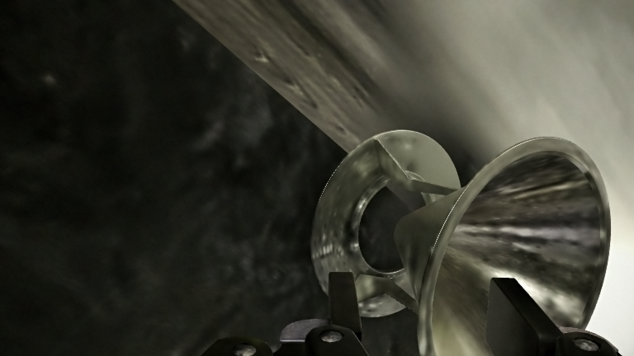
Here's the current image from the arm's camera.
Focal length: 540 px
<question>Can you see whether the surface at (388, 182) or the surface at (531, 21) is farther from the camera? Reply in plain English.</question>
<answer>My answer is the surface at (531, 21).</answer>
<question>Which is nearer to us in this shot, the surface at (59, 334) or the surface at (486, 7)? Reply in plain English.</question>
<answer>The nearer one is the surface at (59, 334).</answer>
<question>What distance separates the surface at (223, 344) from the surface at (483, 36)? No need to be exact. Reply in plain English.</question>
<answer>Roughly 152 centimetres.</answer>
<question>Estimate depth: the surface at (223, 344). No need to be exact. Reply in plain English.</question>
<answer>I'd say 11 centimetres.</answer>
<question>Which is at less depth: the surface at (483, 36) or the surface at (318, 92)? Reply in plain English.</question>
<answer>I'd say the surface at (318, 92).</answer>
